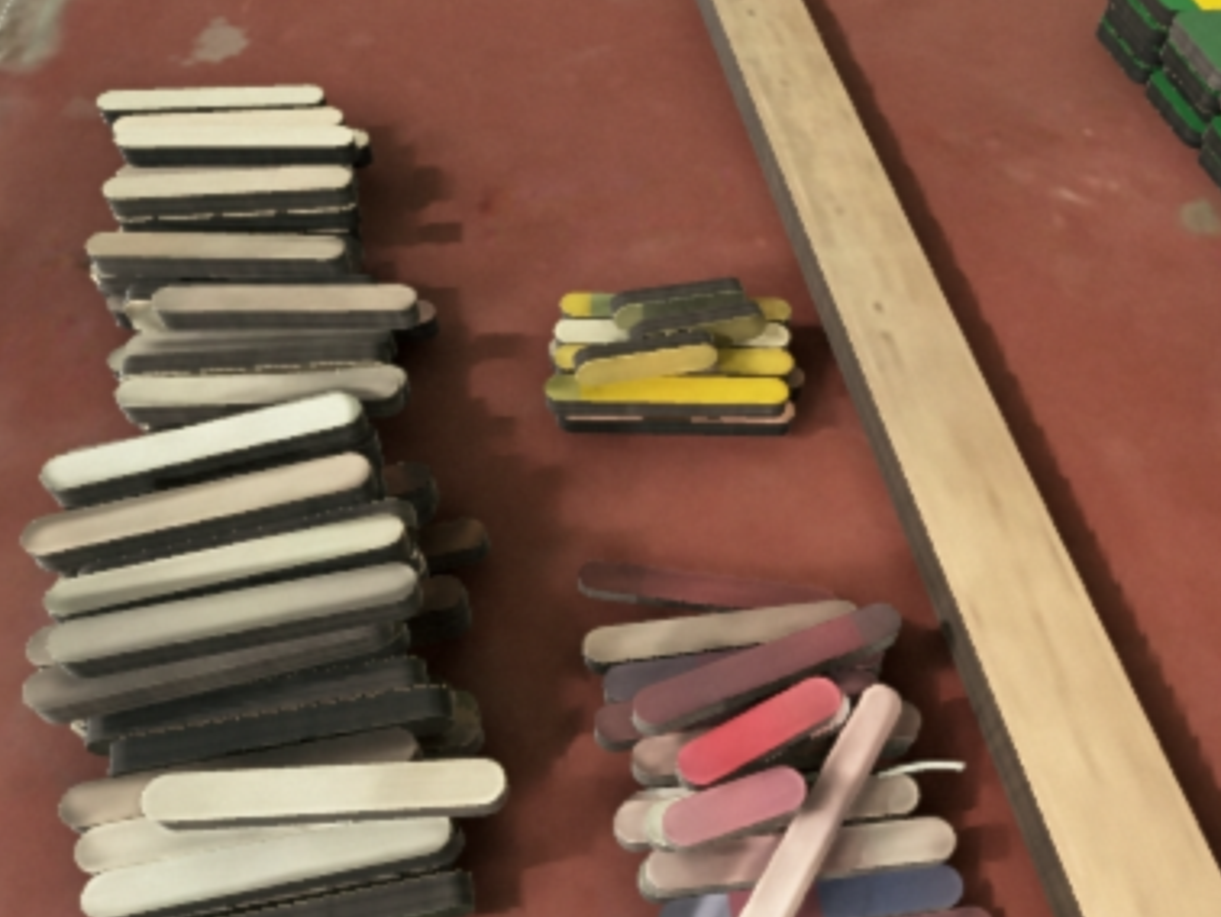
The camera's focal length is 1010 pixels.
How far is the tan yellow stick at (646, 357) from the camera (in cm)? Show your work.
Real size: about 2.8 cm
Edges: (575, 368), (716, 347)
Size in pixels = sqrt((716 - 575)^2 + (368 - 347)^2) = 143 px
Depth = focal length * real size / size in pixels = 1010 * 2.8 / 143 = 19.8 cm
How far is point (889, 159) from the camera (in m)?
0.261
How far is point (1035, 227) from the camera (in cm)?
25.3
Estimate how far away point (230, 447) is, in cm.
16.1
